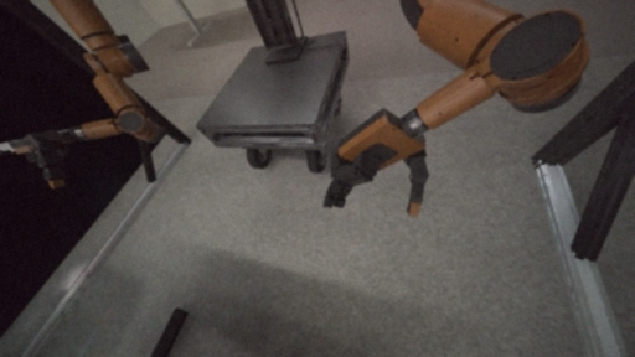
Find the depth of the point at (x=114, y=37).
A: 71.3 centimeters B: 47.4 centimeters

A

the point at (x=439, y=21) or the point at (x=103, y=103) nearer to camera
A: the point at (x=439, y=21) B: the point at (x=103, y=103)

A

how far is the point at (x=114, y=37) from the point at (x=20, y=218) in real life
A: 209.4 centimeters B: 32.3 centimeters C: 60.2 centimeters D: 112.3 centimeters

D

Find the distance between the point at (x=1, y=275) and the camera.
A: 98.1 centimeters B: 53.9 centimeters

A

